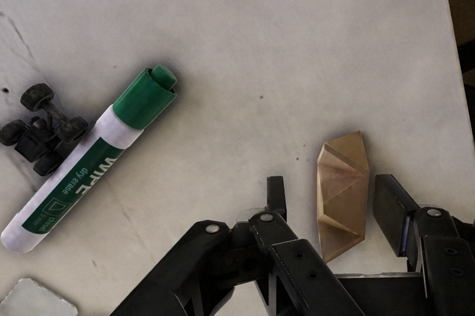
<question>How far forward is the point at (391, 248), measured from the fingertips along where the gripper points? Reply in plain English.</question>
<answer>Approx. 0.6 in.</answer>
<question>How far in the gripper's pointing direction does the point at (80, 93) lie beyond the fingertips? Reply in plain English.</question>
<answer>Estimated 0.7 in.</answer>
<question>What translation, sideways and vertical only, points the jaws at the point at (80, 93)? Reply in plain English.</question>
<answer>Needs 4.6 in to the left and 1.7 in up to point at the point at (80, 93).</answer>
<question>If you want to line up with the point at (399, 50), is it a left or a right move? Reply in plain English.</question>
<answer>My answer: right.</answer>
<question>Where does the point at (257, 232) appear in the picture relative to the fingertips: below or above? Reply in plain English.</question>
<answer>The point at (257, 232) appears below the fingertips in the picture.</answer>
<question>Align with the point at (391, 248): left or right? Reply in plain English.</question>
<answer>Hmm, right.</answer>
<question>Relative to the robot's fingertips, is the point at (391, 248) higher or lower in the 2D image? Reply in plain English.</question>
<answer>In the 2D image, the point at (391, 248) appears lower than the robot's fingertips.</answer>
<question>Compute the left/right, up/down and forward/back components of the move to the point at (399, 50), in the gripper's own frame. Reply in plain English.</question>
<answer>In the gripper's own frame, the offset from the fingertips to the point at (399, 50) is 1.3 in to the right, 2.5 in up and 0.7 in forward.</answer>
